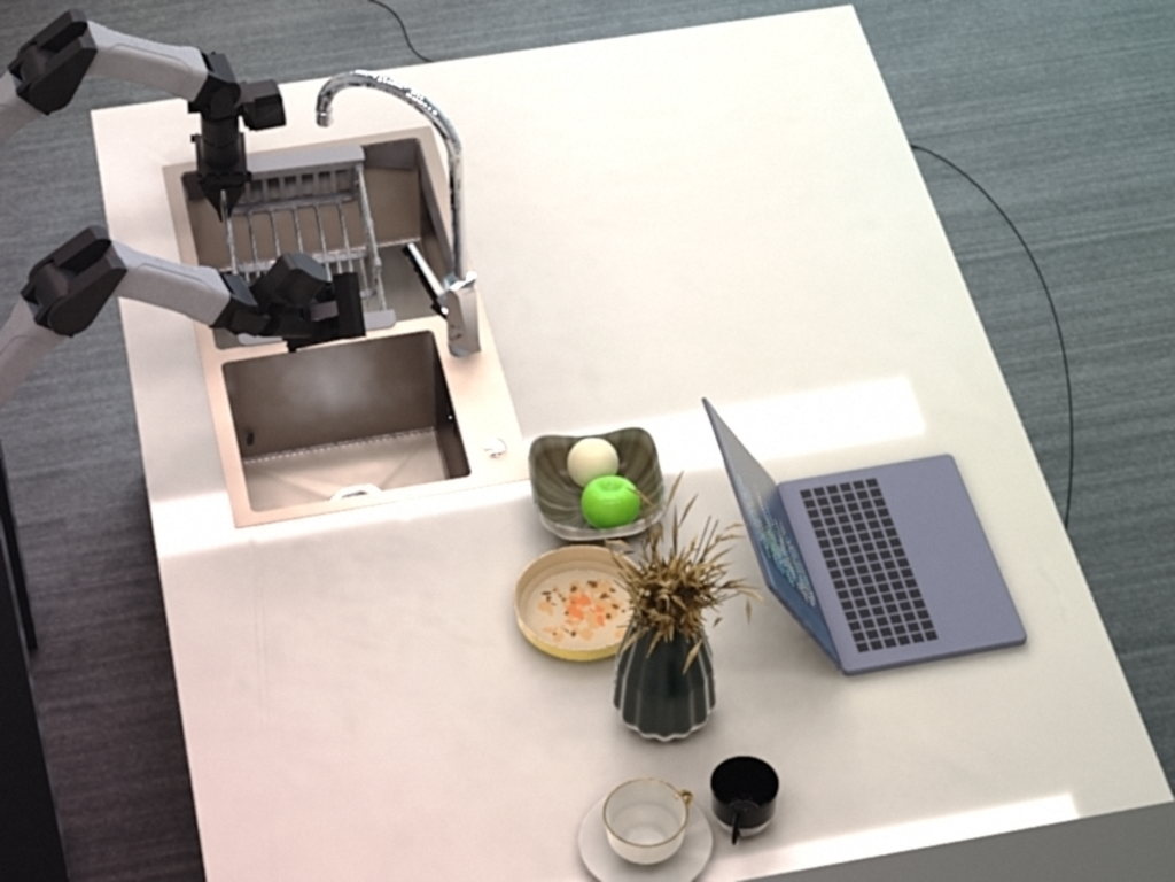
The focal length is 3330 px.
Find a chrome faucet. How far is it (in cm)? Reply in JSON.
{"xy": [451, 303], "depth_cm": 464.5}
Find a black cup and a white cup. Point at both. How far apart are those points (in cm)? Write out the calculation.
Black cup: at (752, 782), depth ≈ 415.6 cm
White cup: at (642, 815), depth ≈ 412.6 cm
Offset across the image ≈ 14.3 cm
Depth offset = 415.6 − 412.6 = 3.0 cm
Straight-line distance = √(offset across the image² + depth offset²) = √(14.3² + 3.0²) = 14.6 cm
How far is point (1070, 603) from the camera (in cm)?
438.9
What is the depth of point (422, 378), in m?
4.81
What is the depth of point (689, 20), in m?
6.47
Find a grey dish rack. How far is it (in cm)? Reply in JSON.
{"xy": [287, 163], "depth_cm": 498.9}
